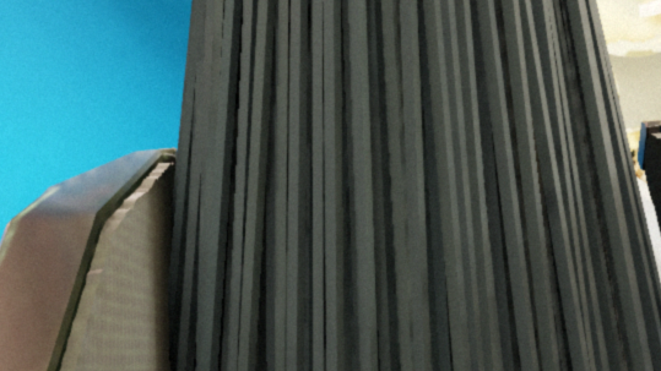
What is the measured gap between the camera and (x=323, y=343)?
3.38 inches

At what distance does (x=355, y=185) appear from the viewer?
0.09 metres

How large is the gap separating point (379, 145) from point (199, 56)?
22mm

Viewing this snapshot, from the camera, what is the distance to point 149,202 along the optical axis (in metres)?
0.09

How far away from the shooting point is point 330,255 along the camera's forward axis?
86 mm

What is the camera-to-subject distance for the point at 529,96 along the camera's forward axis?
0.09 meters

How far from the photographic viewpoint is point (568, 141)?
90 millimetres

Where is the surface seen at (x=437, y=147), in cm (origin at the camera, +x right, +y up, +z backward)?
(0.9, 0.3, -8.6)

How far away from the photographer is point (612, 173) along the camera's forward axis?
0.09 metres

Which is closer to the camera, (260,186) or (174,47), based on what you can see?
(260,186)

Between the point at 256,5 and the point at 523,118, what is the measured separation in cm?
2.6

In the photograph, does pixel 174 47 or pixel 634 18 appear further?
pixel 174 47

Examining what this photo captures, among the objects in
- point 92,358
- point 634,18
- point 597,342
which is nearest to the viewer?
point 92,358

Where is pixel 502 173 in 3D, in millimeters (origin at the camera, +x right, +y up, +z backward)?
(15, 1, -87)

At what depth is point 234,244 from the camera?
90mm

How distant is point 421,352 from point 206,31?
37 mm

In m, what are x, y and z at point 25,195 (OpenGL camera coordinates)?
(-0.067, -0.002, -0.218)

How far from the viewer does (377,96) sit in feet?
0.29

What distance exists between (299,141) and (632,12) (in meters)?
0.13

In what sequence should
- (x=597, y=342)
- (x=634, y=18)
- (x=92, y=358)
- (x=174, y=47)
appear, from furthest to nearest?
(x=174, y=47) > (x=634, y=18) > (x=597, y=342) > (x=92, y=358)
